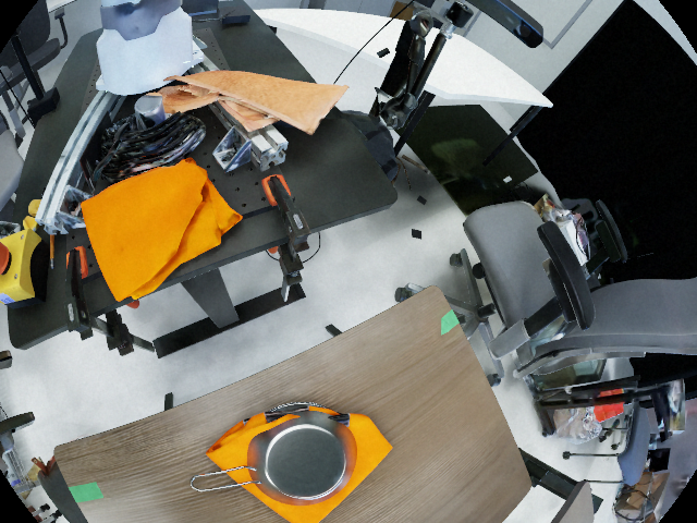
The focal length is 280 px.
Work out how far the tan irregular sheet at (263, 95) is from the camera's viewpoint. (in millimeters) 313
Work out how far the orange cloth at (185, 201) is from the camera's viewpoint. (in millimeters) 267
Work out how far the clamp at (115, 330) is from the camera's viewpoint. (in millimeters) 258
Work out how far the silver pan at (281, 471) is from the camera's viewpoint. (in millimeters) 227
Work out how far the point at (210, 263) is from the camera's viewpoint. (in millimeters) 284
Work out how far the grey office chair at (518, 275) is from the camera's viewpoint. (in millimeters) 763
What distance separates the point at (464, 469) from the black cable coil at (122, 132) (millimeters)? 644
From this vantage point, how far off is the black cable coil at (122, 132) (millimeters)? 232
